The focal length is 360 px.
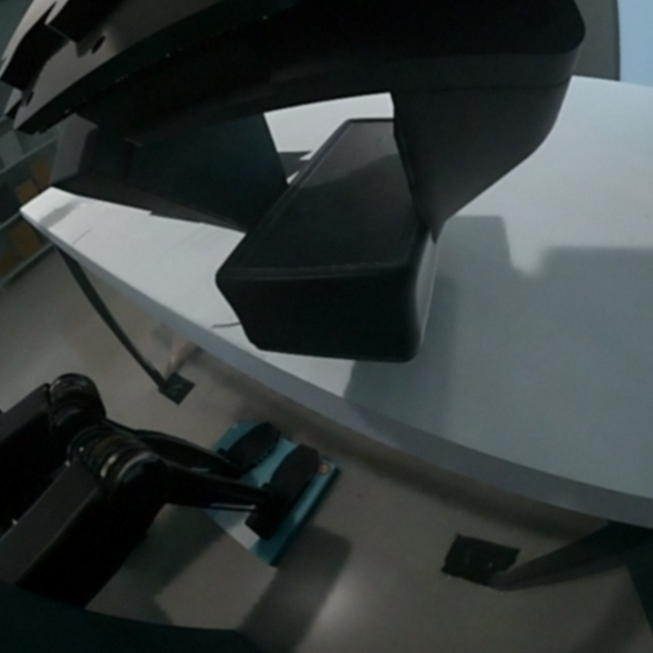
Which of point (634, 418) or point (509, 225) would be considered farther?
point (509, 225)

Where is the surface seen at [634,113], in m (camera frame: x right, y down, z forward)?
(0.392, -0.252, 0.279)

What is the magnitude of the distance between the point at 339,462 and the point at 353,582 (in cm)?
31.7

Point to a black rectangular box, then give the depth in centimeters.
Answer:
(287, 290), 8.0 centimeters

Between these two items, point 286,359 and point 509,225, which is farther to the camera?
point 509,225

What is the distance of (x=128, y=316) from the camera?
1613 millimetres

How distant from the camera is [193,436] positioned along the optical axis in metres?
1.047

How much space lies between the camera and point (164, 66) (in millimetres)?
28

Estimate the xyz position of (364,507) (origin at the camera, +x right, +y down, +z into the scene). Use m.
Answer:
(0.084, 0.436, 0.794)

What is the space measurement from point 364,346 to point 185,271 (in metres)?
0.173

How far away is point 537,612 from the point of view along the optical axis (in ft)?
1.642

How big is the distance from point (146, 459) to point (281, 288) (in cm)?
42.8

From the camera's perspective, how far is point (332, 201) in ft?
0.340

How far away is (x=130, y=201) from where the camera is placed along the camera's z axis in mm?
72

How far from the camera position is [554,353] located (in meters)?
0.116

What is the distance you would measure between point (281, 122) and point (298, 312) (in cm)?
52.0

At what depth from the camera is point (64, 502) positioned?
33.0 centimetres

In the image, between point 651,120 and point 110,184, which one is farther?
point 651,120
